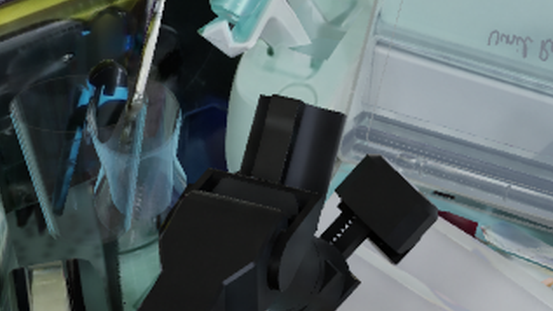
- the depth at the spot at [182, 11]?
- 5.6 feet or so.
- Could you estimate how far the spot at [96, 46] is from the camera?
- The spot at [96, 46] sits about 5.5 feet away.
- Are the camera and the spot at [245, 186] separated by more than 5.4 feet?
- no
- What's the z-distance of the spot at [355, 39] from the camera?
- I'd estimate 5.2 feet.
- What depth does the camera see the spot at [6, 138] at?
- That's 5.5 feet.
- If I'm looking through this camera, how far away is the spot at [252, 88]?
- The depth is 5.1 feet.
